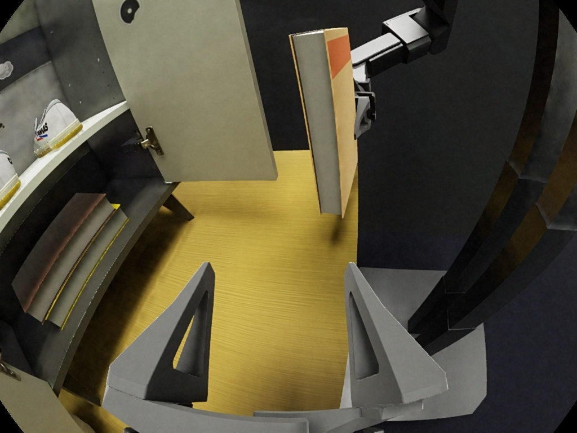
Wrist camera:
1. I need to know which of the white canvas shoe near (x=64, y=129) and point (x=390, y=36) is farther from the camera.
point (x=390, y=36)
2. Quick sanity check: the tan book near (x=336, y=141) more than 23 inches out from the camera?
No
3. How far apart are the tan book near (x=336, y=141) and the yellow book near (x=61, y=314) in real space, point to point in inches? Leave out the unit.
19.9
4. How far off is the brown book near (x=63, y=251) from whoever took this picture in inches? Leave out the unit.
10.1
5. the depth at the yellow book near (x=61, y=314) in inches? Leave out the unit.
9.4
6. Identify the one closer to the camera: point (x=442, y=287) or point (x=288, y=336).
point (x=288, y=336)
